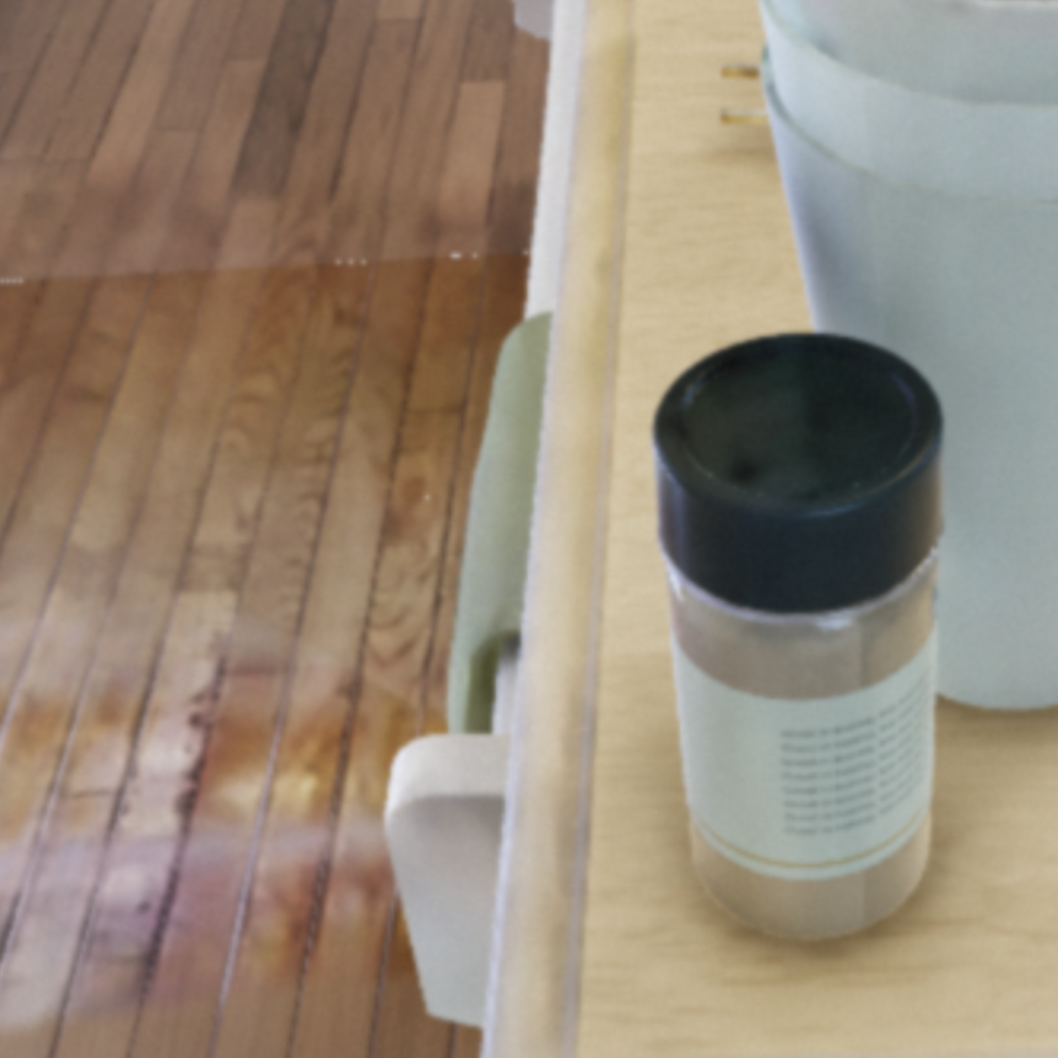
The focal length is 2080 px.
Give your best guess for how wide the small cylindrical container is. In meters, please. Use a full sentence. Measured across, the small cylindrical container comes to 0.043 m.
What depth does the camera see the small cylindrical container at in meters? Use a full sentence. The distance between the lens and the small cylindrical container is 0.299 m.
